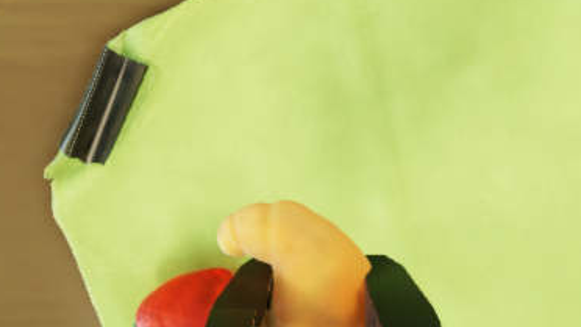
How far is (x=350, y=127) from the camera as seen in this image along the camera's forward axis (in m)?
0.251

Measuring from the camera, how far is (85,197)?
10.37 inches

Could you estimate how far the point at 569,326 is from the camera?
0.895 ft

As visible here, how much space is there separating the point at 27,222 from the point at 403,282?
179 mm

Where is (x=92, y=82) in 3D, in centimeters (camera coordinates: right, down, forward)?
(-7.9, -3.3, 24.3)

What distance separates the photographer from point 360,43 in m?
0.240

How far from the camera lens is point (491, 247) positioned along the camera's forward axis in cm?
26.4

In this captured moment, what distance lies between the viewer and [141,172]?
0.261 meters

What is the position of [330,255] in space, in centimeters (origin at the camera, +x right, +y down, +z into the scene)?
(1.2, 2.7, 17.7)

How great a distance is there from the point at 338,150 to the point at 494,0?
88mm

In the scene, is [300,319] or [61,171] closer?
[300,319]

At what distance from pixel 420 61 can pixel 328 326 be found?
119 mm

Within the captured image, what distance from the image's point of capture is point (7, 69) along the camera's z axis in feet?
0.831

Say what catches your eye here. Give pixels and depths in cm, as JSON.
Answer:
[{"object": "orange croissant", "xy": [270, 235], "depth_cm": 17.8}]

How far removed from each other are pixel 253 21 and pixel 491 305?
0.165 metres

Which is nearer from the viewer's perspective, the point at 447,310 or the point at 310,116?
the point at 310,116

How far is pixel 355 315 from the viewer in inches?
6.98
